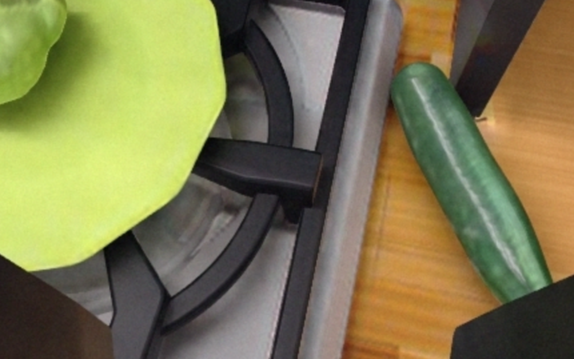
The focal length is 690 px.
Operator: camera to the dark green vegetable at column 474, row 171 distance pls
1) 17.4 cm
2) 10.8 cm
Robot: 1
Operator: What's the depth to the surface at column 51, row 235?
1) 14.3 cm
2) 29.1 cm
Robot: 1
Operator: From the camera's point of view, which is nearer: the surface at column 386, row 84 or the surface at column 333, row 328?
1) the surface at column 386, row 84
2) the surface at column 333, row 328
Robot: 2
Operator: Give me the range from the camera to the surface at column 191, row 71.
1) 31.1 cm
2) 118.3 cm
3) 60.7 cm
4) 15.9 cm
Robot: 4
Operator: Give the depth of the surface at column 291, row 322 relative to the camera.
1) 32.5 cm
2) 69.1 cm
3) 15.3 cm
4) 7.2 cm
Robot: 3
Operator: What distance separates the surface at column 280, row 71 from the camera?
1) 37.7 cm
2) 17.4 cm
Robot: 2
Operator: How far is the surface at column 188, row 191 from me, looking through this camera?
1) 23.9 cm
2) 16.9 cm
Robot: 2
